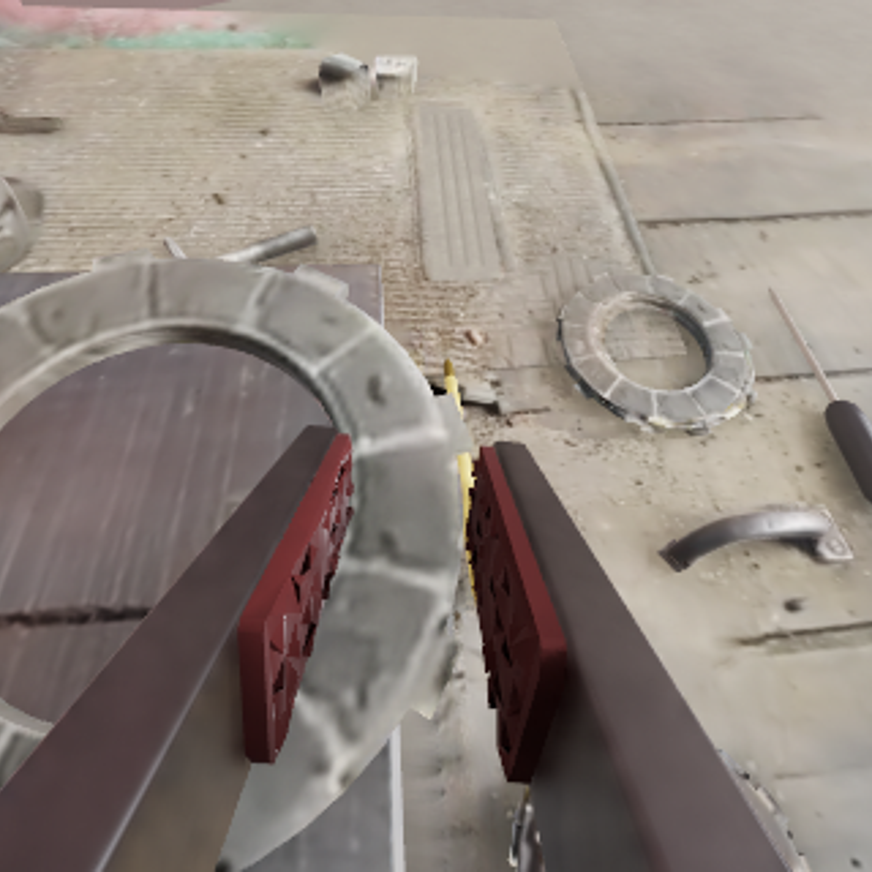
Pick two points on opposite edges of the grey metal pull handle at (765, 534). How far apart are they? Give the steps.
True size ≈ 8.2 cm
Edges: (670, 541), (838, 530)
Apparent size = √((838 - 670)² + (541 - 530)²) = 168 px
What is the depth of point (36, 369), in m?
0.082
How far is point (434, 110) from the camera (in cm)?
37.3
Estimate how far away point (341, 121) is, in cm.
36.2
